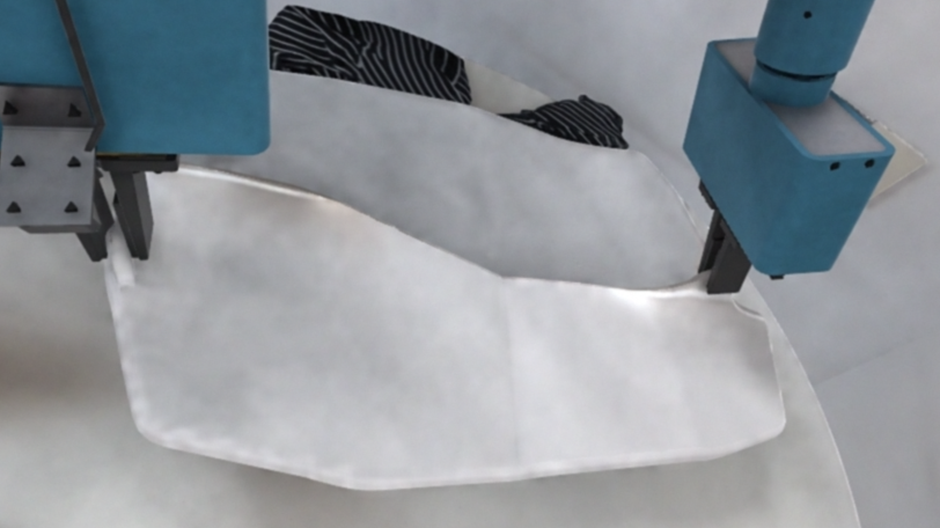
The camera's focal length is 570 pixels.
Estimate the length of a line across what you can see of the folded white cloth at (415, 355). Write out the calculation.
Actual span ≈ 42.1 cm
Edge pixels: (106, 291), (782, 431)
Span in the image = √((782 − 106)² + (431 − 291)²) = 690 px
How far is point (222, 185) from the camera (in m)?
0.340
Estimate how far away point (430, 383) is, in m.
0.322
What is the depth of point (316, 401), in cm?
28.3
